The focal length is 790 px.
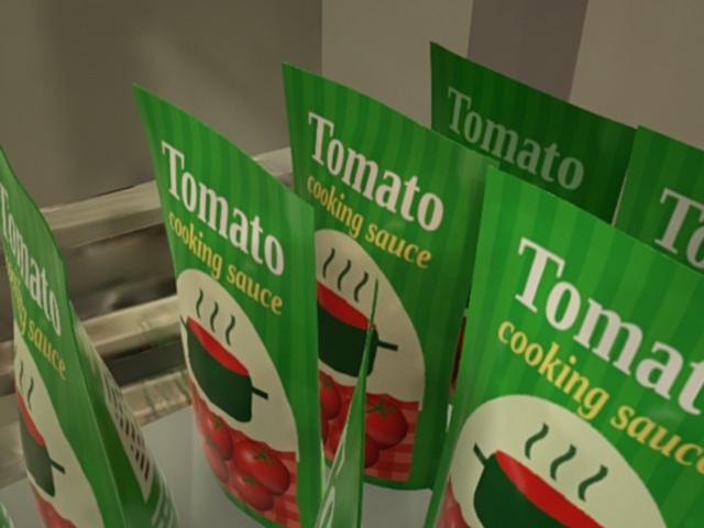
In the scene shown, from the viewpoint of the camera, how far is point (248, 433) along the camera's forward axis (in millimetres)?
287

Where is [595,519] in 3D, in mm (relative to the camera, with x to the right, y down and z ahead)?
(67, 71, 218)

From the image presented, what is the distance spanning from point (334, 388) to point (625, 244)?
0.15m

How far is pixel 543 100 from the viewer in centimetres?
30.0

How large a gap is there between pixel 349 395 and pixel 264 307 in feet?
0.27

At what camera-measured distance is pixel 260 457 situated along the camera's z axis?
290mm

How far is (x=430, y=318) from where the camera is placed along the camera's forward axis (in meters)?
0.28

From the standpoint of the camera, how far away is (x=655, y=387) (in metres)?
0.20

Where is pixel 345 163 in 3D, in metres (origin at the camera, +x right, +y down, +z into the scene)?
(-0.002, -0.038, 0.295)

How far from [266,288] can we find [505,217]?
76 mm

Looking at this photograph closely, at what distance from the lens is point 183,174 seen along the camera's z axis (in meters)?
0.27

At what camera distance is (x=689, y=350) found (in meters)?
0.19

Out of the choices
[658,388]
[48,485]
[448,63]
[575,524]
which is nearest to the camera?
[658,388]

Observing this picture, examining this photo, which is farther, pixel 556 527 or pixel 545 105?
pixel 545 105

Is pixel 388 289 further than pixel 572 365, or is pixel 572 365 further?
pixel 388 289

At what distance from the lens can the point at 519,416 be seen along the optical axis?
232 mm

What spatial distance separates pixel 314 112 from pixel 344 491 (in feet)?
0.67
